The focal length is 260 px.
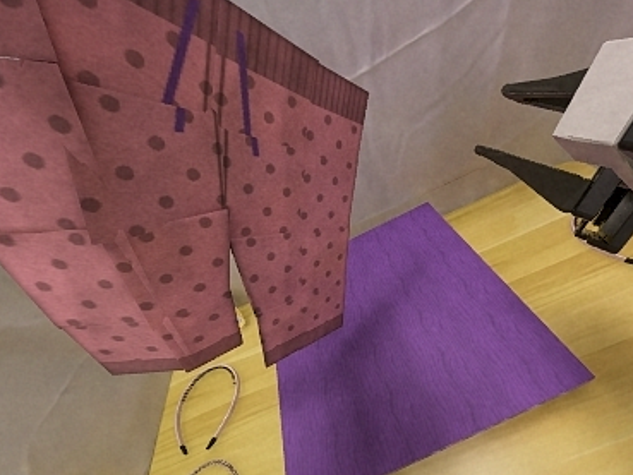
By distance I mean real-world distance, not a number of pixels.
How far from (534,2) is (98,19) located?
0.45 meters

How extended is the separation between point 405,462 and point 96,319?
0.31 m

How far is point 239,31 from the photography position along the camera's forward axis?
0.653 feet

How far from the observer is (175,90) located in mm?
188

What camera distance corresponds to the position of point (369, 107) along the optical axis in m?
0.38

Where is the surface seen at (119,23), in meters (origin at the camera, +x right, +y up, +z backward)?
(-0.093, 0.107, -0.168)

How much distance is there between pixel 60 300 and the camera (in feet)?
0.71

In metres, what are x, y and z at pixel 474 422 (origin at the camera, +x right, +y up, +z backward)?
(0.177, -0.203, -0.233)

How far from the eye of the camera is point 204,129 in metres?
0.20

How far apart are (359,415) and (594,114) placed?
1.140ft

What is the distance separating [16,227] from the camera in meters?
0.19

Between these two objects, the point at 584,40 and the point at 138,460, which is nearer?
the point at 584,40

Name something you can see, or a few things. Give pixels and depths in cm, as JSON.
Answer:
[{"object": "purple rectangular mat", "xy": [469, 374], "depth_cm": 26.4}]

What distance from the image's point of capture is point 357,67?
34.4 centimetres

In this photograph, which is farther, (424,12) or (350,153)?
(424,12)

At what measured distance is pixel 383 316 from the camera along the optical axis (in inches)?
14.62

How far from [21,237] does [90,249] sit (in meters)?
0.03

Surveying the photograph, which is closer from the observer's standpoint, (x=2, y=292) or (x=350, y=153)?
(x=350, y=153)
